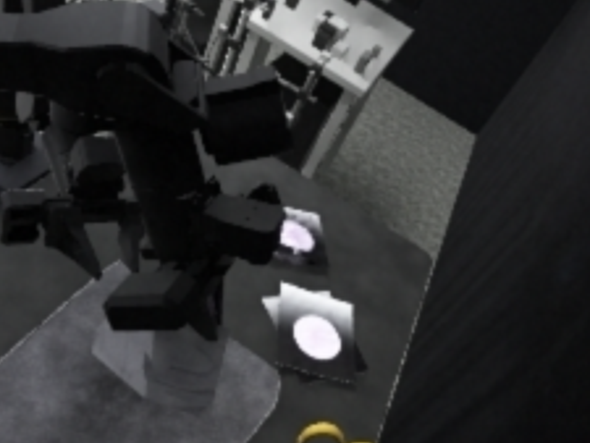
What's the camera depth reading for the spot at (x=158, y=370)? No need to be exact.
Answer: around 57 centimetres
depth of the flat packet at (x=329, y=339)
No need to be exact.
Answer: around 92 centimetres
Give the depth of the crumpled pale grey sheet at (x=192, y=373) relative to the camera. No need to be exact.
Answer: around 57 centimetres
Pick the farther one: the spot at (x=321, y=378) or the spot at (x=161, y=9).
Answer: the spot at (x=161, y=9)
